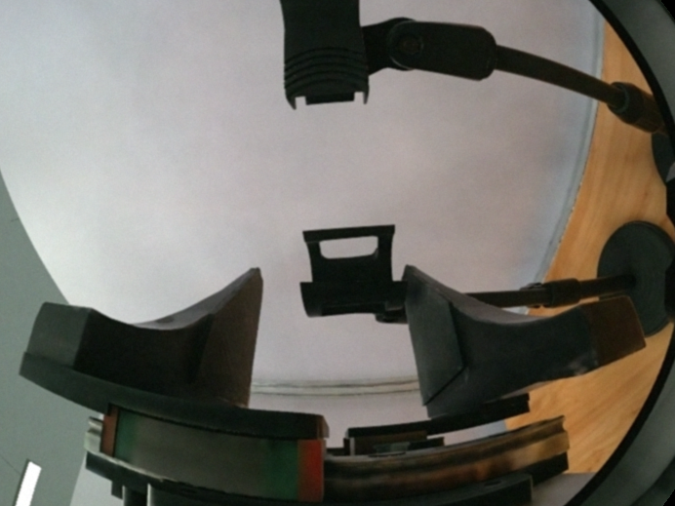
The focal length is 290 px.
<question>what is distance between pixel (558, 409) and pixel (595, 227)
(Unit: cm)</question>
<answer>About 25.1 cm.</answer>
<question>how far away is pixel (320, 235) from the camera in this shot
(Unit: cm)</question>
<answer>I'd say 13.6 cm.</answer>
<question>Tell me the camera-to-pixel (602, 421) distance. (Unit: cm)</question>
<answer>Pixel (602, 421) sits about 19.2 cm away.</answer>
